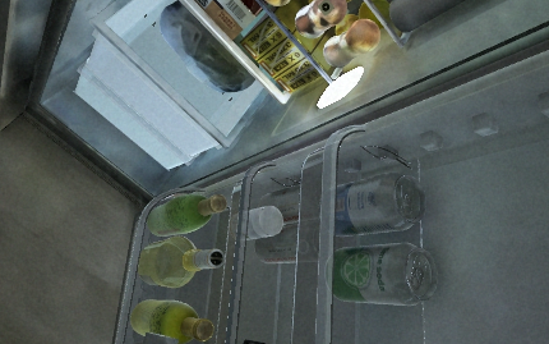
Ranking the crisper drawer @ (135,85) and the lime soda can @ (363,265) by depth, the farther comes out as the crisper drawer.
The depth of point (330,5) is 64.7 centimetres.
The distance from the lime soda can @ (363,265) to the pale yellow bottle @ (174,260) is 35.4 centimetres.
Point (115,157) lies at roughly 130.3 centimetres from the camera.
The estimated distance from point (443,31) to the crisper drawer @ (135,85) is 75.7 centimetres.
